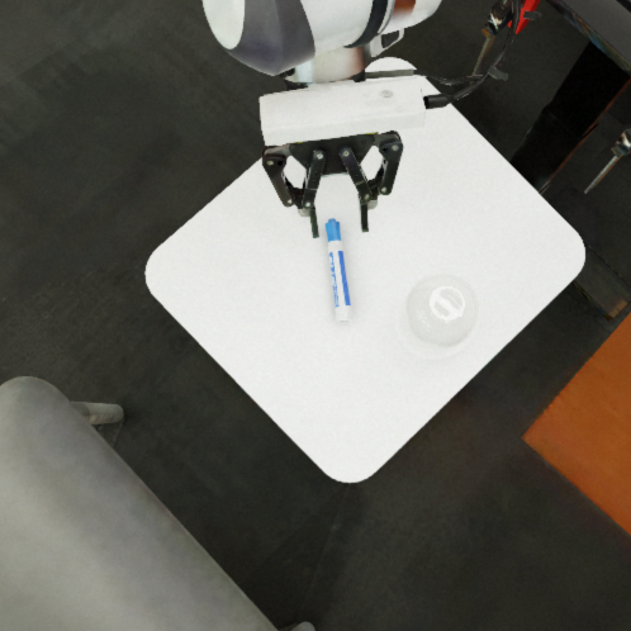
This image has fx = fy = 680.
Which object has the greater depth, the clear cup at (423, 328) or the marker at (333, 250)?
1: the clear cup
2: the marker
2
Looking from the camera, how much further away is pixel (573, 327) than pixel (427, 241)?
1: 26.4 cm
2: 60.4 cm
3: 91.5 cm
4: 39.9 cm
2
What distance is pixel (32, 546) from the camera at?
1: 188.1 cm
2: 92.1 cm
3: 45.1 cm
2
